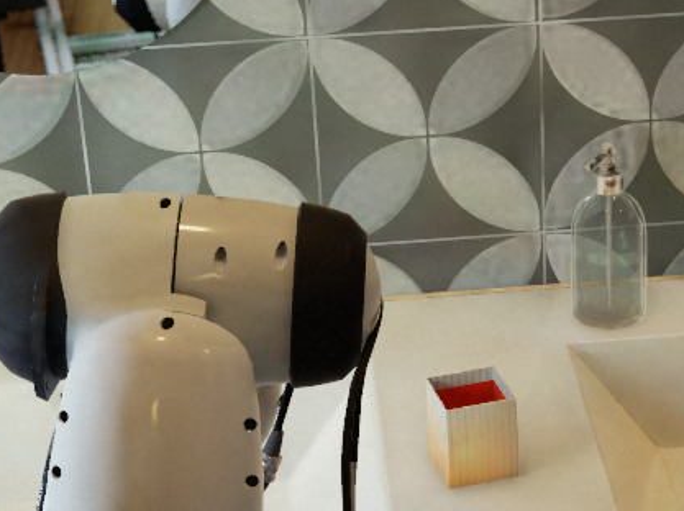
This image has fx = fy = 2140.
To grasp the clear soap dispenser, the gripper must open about 0.07 meters.
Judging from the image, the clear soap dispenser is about 0.19 meters long.
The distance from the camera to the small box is 1.85 meters.
